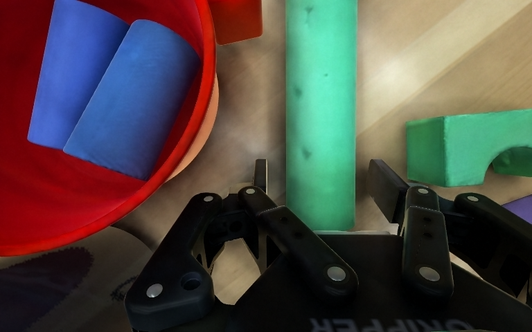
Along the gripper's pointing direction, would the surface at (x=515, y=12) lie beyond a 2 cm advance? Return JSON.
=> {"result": true}
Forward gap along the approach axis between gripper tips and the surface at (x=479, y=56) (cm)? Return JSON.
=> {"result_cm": 2.9}
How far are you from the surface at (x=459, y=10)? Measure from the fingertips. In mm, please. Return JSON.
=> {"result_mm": 135}
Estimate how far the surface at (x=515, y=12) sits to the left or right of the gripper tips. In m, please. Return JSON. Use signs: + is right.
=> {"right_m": 0.125}
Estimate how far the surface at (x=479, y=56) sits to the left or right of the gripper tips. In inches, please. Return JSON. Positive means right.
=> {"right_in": 4.1}
